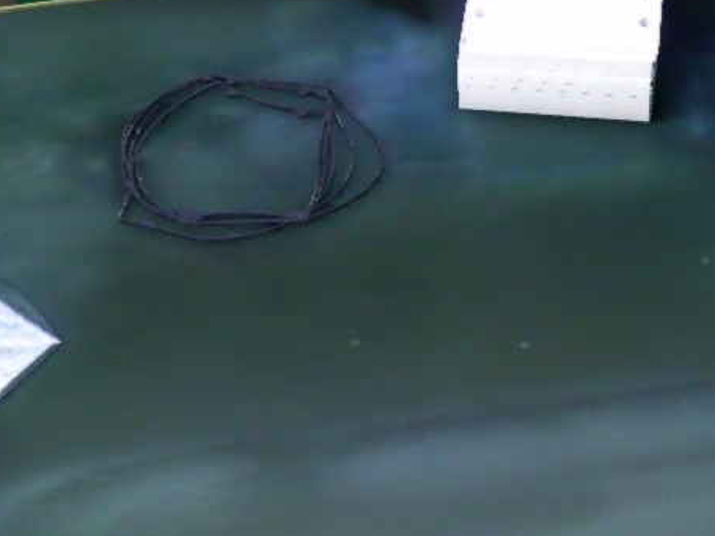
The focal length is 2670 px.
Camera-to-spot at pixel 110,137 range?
1.47m

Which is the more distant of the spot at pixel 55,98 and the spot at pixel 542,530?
The spot at pixel 55,98

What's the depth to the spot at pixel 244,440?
1.31m

